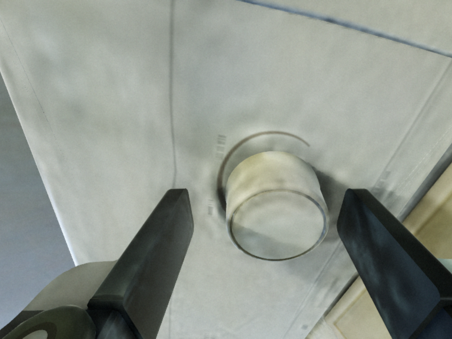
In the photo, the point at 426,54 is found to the right of the gripper.
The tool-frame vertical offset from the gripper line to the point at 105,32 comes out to 5.7 cm up.
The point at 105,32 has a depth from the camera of 5.4 cm.
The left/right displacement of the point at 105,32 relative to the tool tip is 4.8 cm to the left.
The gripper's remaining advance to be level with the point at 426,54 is 0.7 cm.
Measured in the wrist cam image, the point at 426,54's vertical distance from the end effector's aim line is 5.1 cm up.
